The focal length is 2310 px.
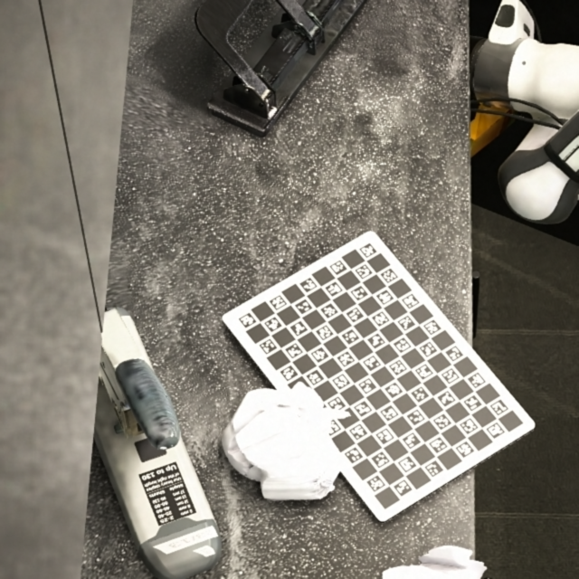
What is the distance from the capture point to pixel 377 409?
2.438m

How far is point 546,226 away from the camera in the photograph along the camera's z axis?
3471 mm

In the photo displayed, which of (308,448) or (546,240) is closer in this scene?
(308,448)

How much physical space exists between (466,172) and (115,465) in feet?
1.774

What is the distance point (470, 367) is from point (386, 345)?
94mm

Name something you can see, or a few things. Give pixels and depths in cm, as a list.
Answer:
- crumpled white paper [297, 452]: 233.4 cm

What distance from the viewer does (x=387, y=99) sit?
8.777 feet

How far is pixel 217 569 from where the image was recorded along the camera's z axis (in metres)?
2.357

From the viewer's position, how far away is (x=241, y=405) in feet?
7.872

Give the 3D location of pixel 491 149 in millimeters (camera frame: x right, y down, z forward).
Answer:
(297, -205, 3382)

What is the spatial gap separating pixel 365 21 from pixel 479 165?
0.729 metres

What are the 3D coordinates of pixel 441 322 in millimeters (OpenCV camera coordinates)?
(165, 36, 2495)

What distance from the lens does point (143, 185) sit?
2.619 metres

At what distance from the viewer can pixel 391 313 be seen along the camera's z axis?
2501 millimetres

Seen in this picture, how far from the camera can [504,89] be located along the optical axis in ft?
9.026

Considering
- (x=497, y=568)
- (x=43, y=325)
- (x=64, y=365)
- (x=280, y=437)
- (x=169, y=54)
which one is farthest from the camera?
(x=497, y=568)

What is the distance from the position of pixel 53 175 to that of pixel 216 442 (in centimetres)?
99.4

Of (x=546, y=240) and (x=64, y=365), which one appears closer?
(x=64, y=365)
